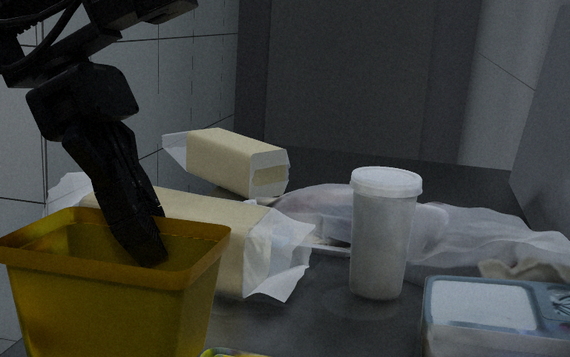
[INFO] sensor-to-frosted tall jar seen at (389,237) distance: 73 cm
[INFO] measured depth of point (452,200): 120 cm
[INFO] range to point (453,298): 66 cm
